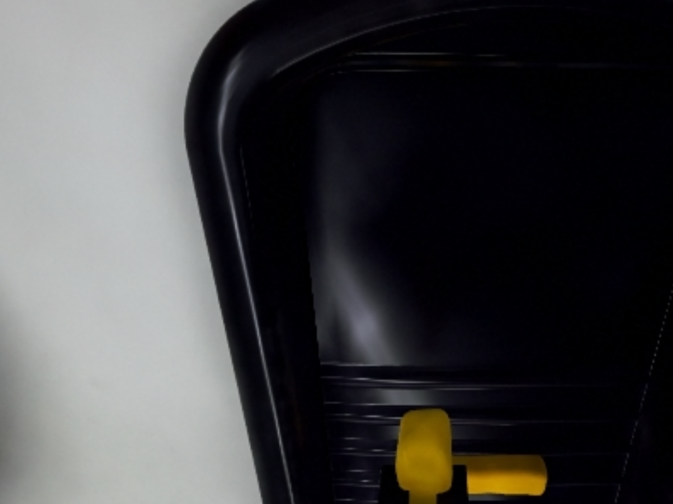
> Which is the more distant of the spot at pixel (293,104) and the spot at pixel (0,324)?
The spot at pixel (0,324)
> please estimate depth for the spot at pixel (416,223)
About 13.8 centimeters
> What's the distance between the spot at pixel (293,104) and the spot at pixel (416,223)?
About 4.8 centimeters
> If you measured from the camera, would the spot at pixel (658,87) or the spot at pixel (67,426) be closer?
The spot at pixel (658,87)
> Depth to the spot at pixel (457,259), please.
About 14.0 centimeters
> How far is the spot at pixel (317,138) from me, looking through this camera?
About 13.4 centimeters
